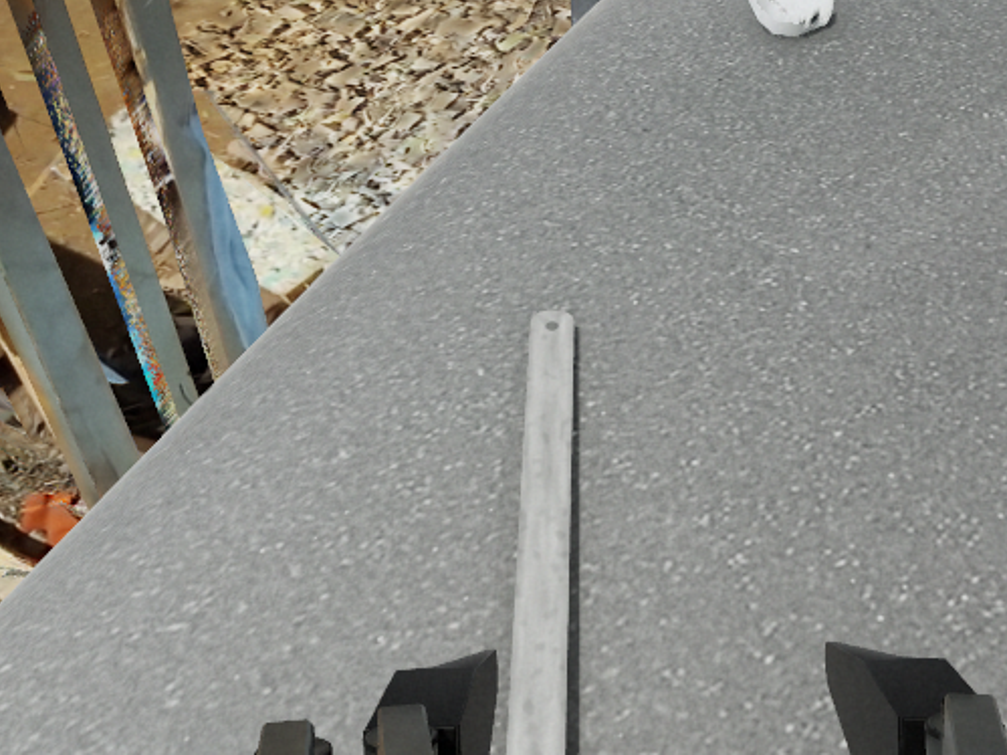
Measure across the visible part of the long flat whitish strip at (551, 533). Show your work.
Real span ≈ 1.3 cm
Opposite edges: (519, 532), (569, 534)
Apparent span = √((569 − 519)² + (534 − 532)²) = 50 px
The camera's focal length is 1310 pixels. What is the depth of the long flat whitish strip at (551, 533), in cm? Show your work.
Distance from the camera = focal length × real span / apparent span = 1310 × 1.3 / 50 = 34.1 cm
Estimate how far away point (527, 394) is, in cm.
37.7
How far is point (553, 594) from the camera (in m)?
0.327
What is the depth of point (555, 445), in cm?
36.3
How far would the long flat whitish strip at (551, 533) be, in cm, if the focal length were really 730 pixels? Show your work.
Distance from the camera = focal length × real span / apparent span = 730 × 1.3 / 50 = 19.0 cm
